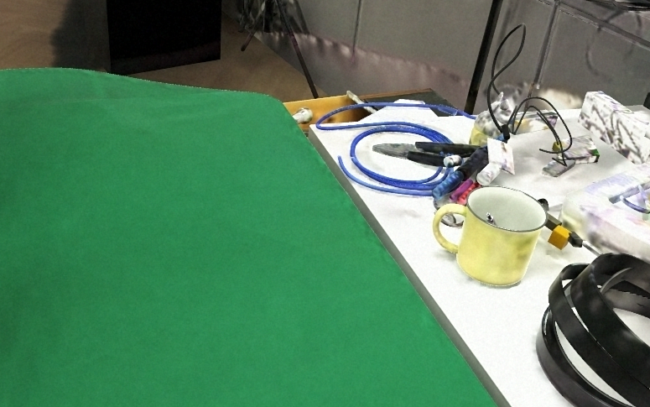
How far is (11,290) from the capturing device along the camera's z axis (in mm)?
722

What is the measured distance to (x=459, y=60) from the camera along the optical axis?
7.415ft

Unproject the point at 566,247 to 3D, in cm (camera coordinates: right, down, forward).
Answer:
(31.5, 5.8, 93.9)

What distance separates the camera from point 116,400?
2.048 ft

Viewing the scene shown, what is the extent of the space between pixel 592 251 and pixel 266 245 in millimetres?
390

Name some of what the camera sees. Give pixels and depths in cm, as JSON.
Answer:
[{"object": "yellow mug", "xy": [487, 248], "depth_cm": 82.3}, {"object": "black coiled band", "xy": [647, 359], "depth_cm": 64.4}]

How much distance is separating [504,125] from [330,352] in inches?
20.04

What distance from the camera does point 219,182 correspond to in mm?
928

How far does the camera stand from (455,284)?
849 mm

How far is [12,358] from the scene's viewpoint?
0.65 m

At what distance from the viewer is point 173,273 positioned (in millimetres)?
767

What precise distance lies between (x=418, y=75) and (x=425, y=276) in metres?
1.68

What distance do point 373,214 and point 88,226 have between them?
350 millimetres

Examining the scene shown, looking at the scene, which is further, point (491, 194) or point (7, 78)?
point (7, 78)

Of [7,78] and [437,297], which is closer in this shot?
[437,297]

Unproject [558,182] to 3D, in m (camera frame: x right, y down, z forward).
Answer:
(0.352, -0.032, 1.086)

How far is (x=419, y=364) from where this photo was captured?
27.46 inches

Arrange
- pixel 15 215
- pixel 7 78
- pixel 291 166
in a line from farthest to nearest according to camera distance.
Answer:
pixel 7 78 → pixel 291 166 → pixel 15 215
